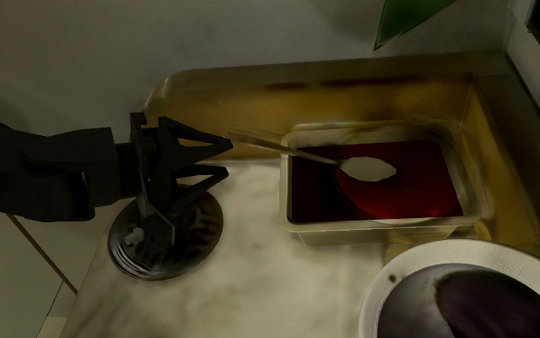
(1) Assess if the point at <49, 278> is at a larger distance from the camera than the point at <108, 174>. Return a boolean.
Solution: True
(2) How far off is the spoon at <373, 166> from whoever took this picture?
Solution: 458 millimetres
(3) Estimate how far from the lens the point at <510, 231> is.
Solution: 361 millimetres
(4) What's the distance from my viewpoint to the point at <418, 122>?
Solution: 492 millimetres
(5) Find the distance between the point at <500, 198> and the camera.
Solution: 380 millimetres
(6) Estimate the distance between the camera and the point at <149, 247>.
Solution: 378 millimetres
